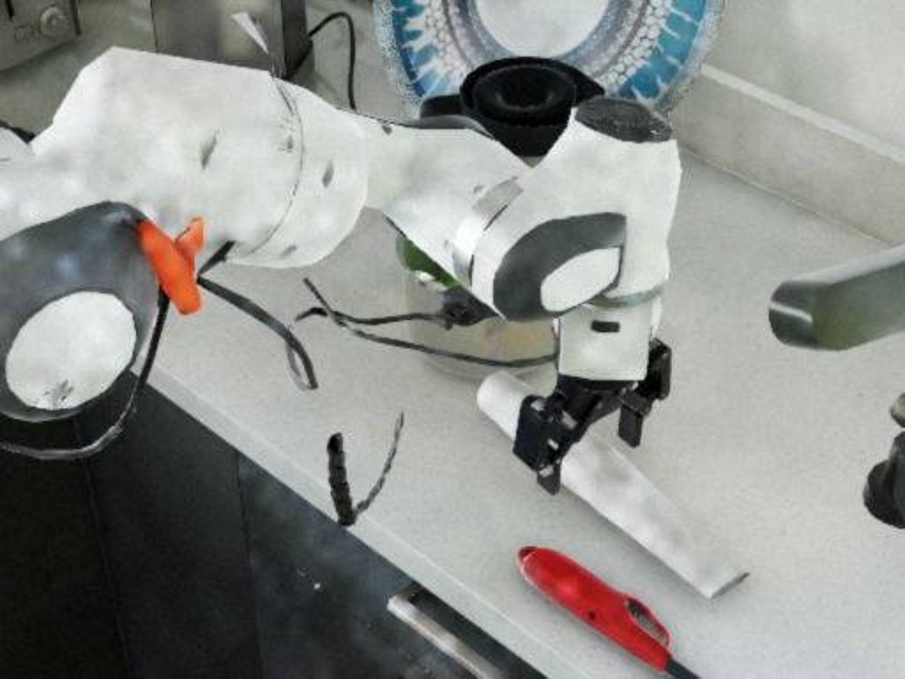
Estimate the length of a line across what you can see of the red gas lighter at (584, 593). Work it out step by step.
True size: about 14.5 cm
Edges: (520, 550), (667, 649)
Size in the image = sqrt((667 - 520)^2 + (649 - 550)^2) = 177 px
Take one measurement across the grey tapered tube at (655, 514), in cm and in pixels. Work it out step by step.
True size: about 4.3 cm
Edges: (634, 539), (668, 500)
Size in the image = sqrt((668 - 634)^2 + (539 - 500)^2) = 52 px
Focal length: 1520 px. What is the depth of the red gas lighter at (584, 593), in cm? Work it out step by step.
Distance from the camera = focal length * true size / size in the image = 1520 * 14.5 / 177 = 124.5 cm
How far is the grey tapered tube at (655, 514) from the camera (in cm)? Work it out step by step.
Distance from the camera = focal length * true size / size in the image = 1520 * 4.3 / 52 = 125.7 cm
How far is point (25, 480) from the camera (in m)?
1.67
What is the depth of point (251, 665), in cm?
168.2
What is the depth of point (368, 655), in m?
1.46
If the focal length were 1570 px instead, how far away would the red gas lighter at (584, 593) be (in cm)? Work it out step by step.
Distance from the camera = focal length * true size / size in the image = 1570 * 14.5 / 177 = 128.6 cm
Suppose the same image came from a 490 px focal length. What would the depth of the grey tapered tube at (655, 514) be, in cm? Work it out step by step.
Distance from the camera = focal length * true size / size in the image = 490 * 4.3 / 52 = 40.5 cm
